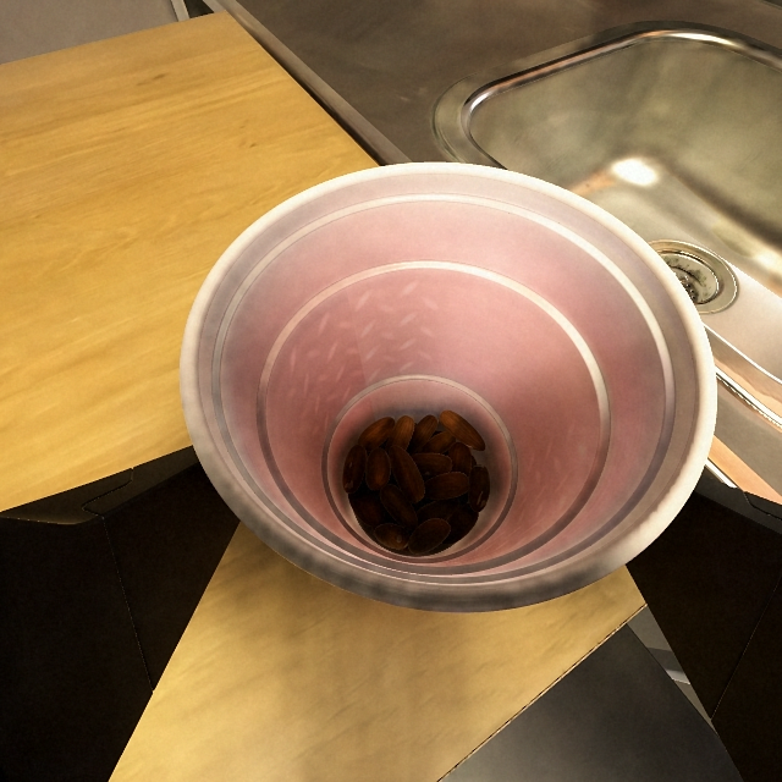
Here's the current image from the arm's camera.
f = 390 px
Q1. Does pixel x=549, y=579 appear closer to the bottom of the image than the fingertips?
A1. Yes.

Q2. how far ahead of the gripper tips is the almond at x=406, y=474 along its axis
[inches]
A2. 1.4 in or so.

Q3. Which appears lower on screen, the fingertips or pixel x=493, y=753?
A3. In the 2D image, pixel x=493, y=753 appears lower than the fingertips.

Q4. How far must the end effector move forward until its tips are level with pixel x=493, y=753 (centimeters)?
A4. Roughly 4.3 cm ahead of the tips.

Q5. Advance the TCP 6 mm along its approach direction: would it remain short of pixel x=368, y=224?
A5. Yes

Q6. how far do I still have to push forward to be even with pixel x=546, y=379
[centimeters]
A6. Roughly 1.8 cm.

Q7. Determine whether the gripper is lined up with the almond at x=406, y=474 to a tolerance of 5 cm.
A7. Yes

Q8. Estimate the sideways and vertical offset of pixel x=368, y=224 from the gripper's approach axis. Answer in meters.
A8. You'd move 0.015 m left and 0.058 m up.

